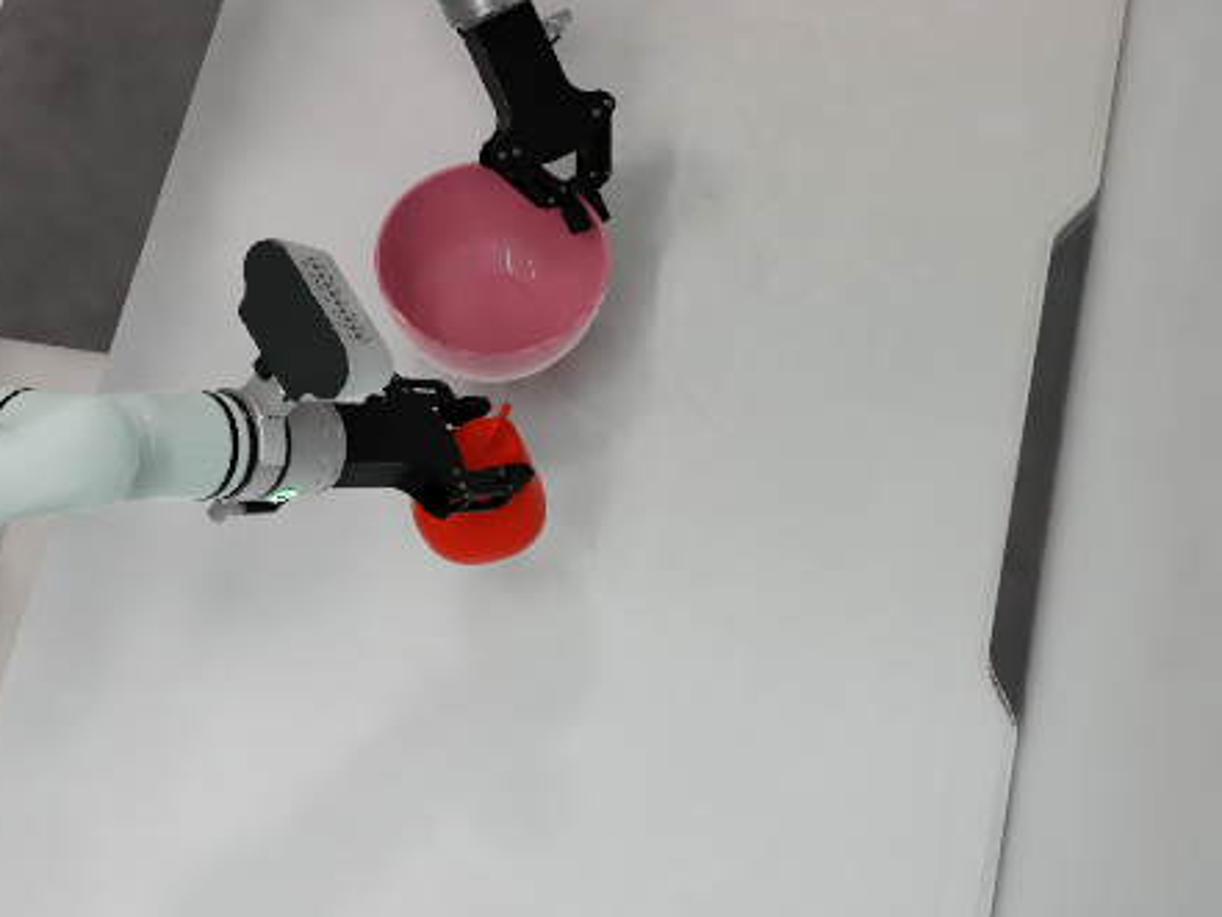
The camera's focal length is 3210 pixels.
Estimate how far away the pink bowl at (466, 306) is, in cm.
201.0
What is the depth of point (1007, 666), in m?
2.160
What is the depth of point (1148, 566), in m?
1.360
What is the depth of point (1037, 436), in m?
2.302
